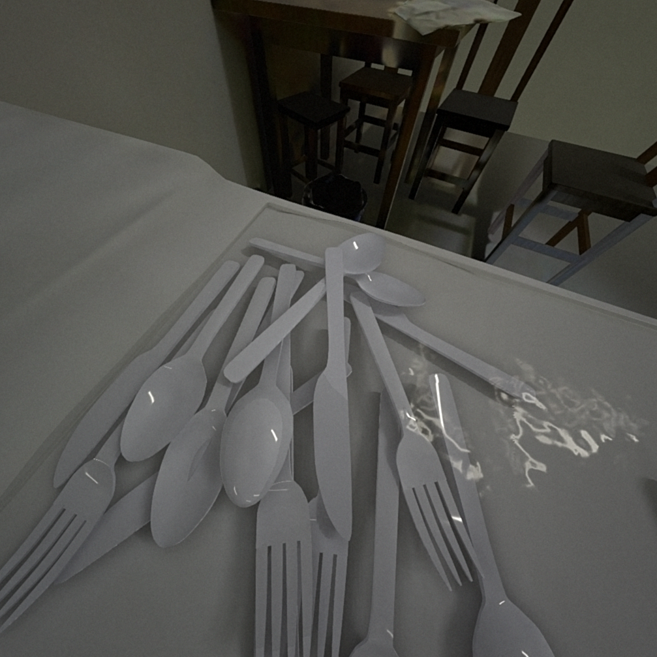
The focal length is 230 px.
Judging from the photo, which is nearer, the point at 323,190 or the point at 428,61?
the point at 428,61

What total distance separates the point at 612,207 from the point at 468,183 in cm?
63.2

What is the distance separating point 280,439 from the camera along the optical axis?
105 millimetres

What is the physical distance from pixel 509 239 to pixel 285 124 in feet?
3.882

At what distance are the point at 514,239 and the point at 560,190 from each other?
8.66 inches

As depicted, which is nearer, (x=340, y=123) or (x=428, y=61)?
(x=428, y=61)

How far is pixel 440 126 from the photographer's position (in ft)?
3.756

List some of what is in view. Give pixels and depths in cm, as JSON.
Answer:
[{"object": "spoon", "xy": [245, 458], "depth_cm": 9.8}, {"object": "stool", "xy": [319, 110], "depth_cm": 103.4}, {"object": "knife", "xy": [335, 369], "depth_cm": 12.6}, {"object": "chair", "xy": [467, 117], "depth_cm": 107.4}]

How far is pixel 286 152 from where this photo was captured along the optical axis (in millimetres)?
1219

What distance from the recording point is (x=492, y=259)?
3.694ft

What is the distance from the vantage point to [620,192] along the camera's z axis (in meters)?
0.799

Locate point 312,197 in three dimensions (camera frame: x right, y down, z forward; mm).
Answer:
(-81, -614, 1075)

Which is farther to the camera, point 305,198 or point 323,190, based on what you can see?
point 323,190

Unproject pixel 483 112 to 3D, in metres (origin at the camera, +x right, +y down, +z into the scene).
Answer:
(0.729, -1.023, 1.094)

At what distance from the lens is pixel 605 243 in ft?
2.922

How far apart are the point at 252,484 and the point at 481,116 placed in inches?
63.47

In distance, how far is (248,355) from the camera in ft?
0.407

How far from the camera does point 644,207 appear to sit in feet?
2.513
